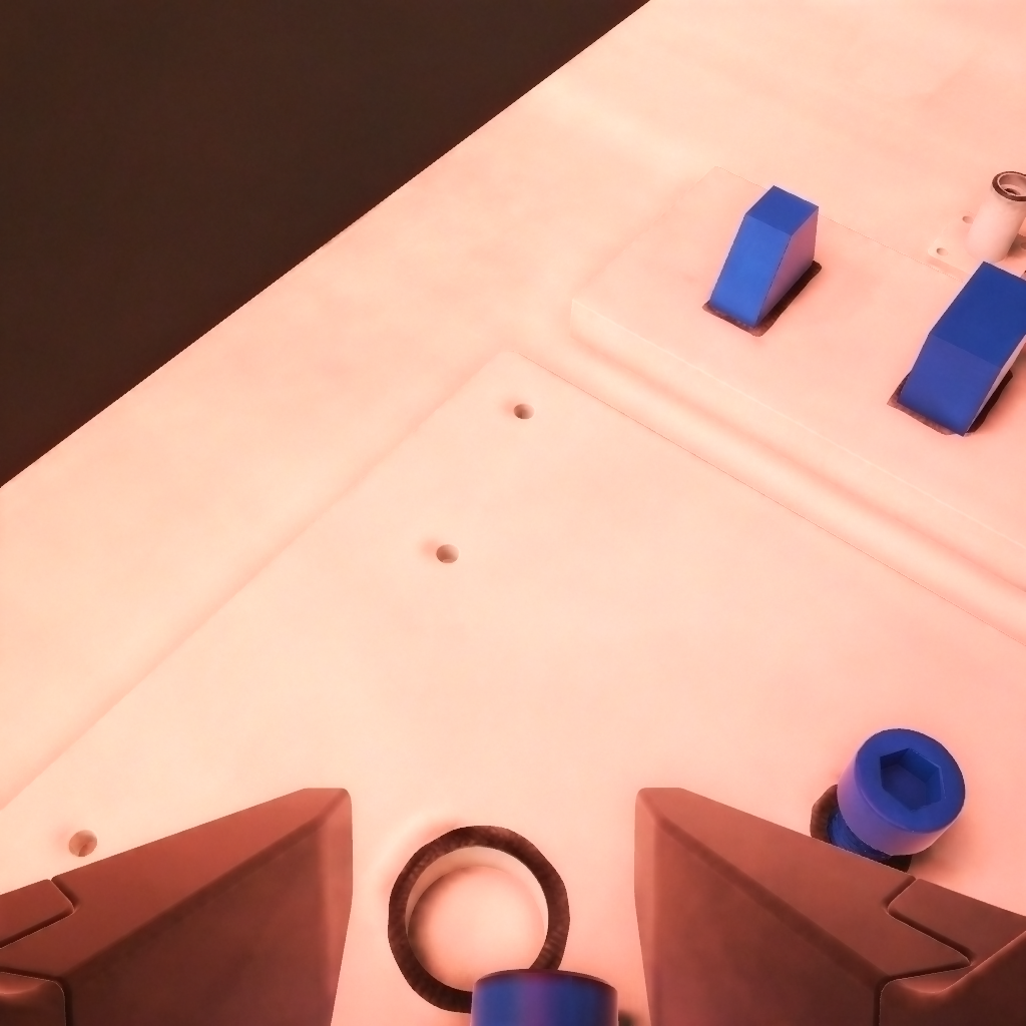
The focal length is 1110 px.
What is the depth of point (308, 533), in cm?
16.4
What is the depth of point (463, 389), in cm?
18.2
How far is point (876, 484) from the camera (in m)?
0.18
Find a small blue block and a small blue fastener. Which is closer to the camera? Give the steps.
Small blue block: pixel (759, 259), depth: about 18.6 cm
Small blue fastener: pixel (900, 817), depth: about 12.3 cm
Depths: 12.3 < 18.6
Answer: small blue fastener
